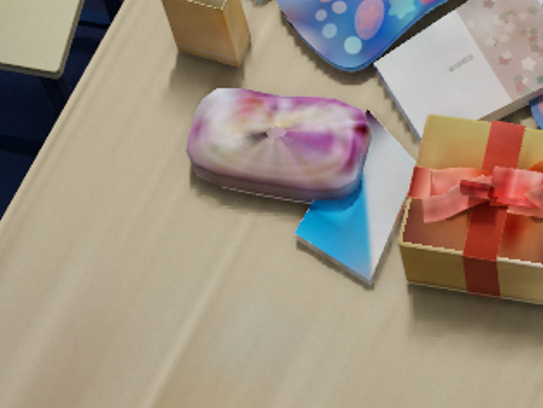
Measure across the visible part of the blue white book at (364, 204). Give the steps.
Physical size ≈ 17.4 cm
Edge pixels: (331, 260), (400, 145)
Size in the image = √((400 − 331)² + (260 − 145)²) = 134 px
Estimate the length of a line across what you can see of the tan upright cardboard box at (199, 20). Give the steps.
Physical size ≈ 9.6 cm
Edge pixels: (168, 20), (245, 20)
Size in the image = 245 − 168 = 77 px
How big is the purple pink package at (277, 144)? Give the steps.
Physical size ≈ 22.2 cm
Edge pixels: (188, 132), (366, 157)
Size in the image = √((366 − 188)² + (157 − 132)²) = 180 px
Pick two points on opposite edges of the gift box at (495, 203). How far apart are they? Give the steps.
Physical size ≈ 21.4 cm
Edge pixels: (479, 295), (511, 122)
Size in the image = √((511 − 479)² + (295 − 122)²) = 176 px
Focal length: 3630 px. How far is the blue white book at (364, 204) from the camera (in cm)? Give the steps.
Distance from the camera = focal length × physical size / size in the image = 3630 × 17.4 / 134 = 471.4 cm
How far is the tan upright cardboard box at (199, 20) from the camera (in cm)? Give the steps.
Distance from the camera = focal length × physical size / size in the image = 3630 × 9.6 / 77 = 452.6 cm
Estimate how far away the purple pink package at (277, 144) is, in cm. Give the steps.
Distance from the camera = focal length × physical size / size in the image = 3630 × 22.2 / 180 = 447.7 cm
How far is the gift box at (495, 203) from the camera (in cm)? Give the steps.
Distance from the camera = focal length × physical size / size in the image = 3630 × 21.4 / 176 = 441.4 cm
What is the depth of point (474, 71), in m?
4.509
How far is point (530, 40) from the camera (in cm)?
452.1
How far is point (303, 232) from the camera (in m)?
4.450
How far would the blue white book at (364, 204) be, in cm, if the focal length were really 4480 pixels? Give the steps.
Distance from the camera = focal length × physical size / size in the image = 4480 × 17.4 / 134 = 581.7 cm
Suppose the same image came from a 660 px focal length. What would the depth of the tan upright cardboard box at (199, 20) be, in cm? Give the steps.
Distance from the camera = focal length × physical size / size in the image = 660 × 9.6 / 77 = 82.3 cm
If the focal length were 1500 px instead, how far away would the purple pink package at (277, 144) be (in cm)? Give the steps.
Distance from the camera = focal length × physical size / size in the image = 1500 × 22.2 / 180 = 185.0 cm
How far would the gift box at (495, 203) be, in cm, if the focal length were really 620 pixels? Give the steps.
Distance from the camera = focal length × physical size / size in the image = 620 × 21.4 / 176 = 75.4 cm
